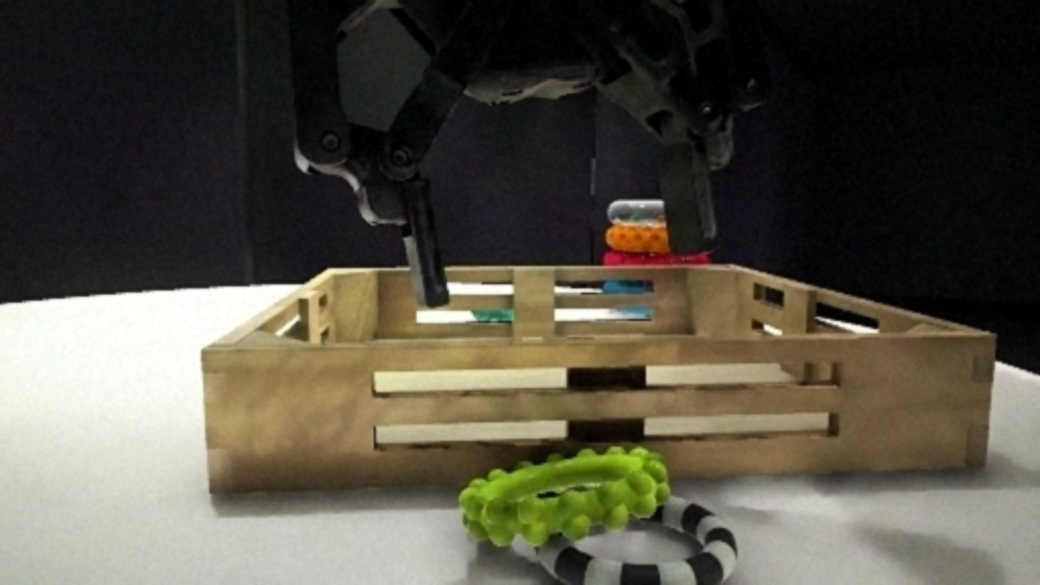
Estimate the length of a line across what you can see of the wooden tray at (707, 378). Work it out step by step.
True size: about 29.8 cm
Edge pixels: (203, 384), (995, 355)
Size in pixels = sqrt((995 - 203)^2 + (384 - 355)^2) = 793 px
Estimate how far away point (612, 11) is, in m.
0.226
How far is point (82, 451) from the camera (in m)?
0.320
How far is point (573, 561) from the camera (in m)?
0.206
